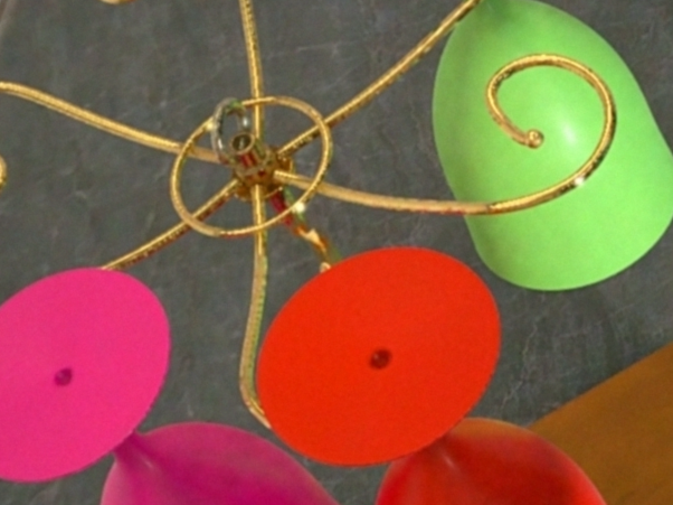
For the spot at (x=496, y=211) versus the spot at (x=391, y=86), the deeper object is the spot at (x=391, y=86).
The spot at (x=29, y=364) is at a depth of 2.6 feet.
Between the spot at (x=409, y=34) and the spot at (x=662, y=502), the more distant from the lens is the spot at (x=409, y=34).
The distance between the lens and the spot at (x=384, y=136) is 4.1 feet.
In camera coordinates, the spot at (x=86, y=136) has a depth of 4.4 feet.
